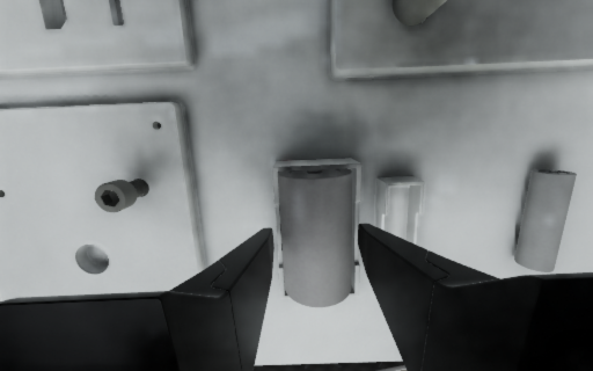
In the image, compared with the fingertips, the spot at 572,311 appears lower.
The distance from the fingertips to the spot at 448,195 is 8cm.
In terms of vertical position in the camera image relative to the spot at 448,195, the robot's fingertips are further down.
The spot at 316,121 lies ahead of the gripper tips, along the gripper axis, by 3cm.
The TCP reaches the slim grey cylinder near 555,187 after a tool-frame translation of 11cm right, 2cm up and 1cm forward.
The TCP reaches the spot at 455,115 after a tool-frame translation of 7cm right, 5cm up and 3cm forward.
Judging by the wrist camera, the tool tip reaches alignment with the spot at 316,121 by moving up.
